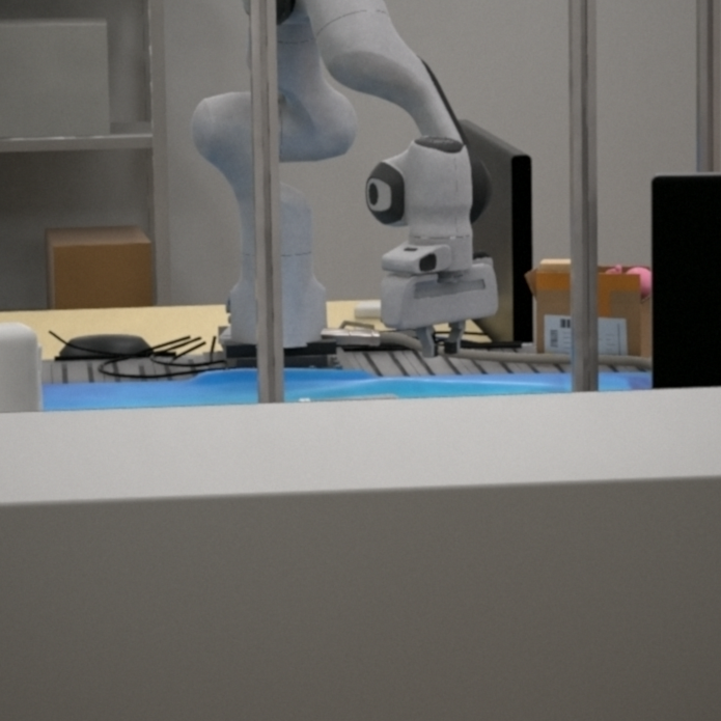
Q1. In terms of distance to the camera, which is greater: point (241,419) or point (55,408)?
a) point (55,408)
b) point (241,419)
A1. a

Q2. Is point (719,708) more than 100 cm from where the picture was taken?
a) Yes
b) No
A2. a

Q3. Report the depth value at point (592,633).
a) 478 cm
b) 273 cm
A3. b

